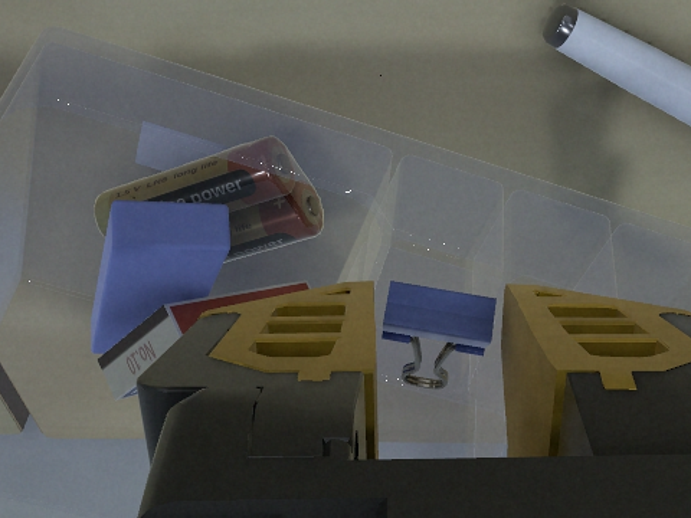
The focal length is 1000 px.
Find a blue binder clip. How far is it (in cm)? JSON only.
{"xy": [402, 308], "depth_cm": 17.4}
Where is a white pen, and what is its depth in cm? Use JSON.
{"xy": [579, 35], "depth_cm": 20.0}
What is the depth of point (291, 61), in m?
0.222
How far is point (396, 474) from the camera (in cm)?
9.1
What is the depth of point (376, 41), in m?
0.217
